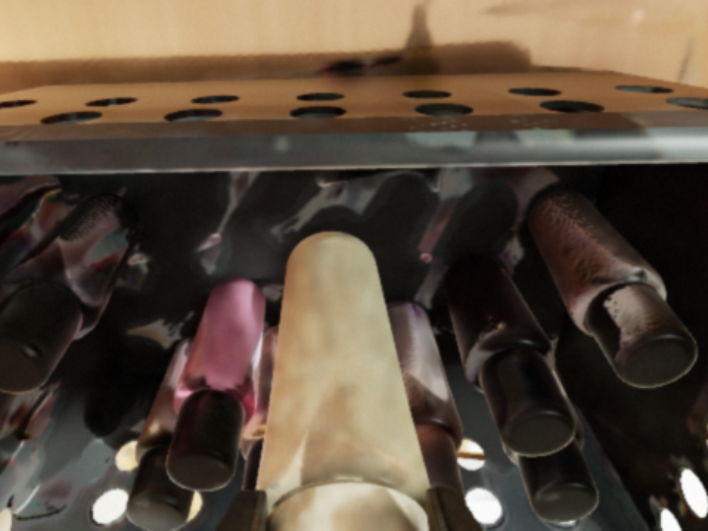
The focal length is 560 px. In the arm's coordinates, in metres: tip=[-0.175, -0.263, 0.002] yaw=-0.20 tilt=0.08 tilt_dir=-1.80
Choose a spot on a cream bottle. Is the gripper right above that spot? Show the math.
Cream bottle: at (323, 309)
Spot straight below the gripper: (341, 270)
Error right in the picture ≈ -0.005 m
Error up in the picture ≈ 0.014 m (as if seen from straight overhead; perspective puts the point's pixel below the landing spot)
Picture right, in the arm's axes = (cos(yaw), sin(yaw)) = (cos(-0.20), sin(-0.20)) = (0.980, -0.199)
Picture up, in the arm's axes = (-sin(yaw), cos(yaw)) = (0.199, 0.980)
Move = error right × picture right + error up × picture up = -0.005 × (0.980, -0.199) + 0.014 × (0.199, 0.980) = (-0.002, 0.015) m
Goal = tip + move = (-0.175, -0.263) + (-0.002, 0.015) = (-0.177, -0.248) m
Length of the move = √((-0.002)² + 0.015²) = 0.015 m
Lined up (within 0.02 m)? 0.015 < 0.02, so yes
